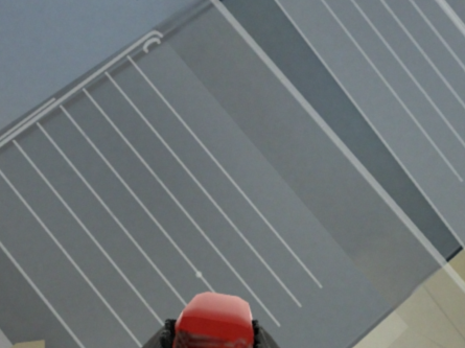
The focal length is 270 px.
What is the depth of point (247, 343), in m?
0.073
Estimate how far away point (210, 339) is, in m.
0.073
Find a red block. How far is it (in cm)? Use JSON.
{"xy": [205, 326], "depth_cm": 7.4}
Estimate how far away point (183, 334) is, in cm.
7.4
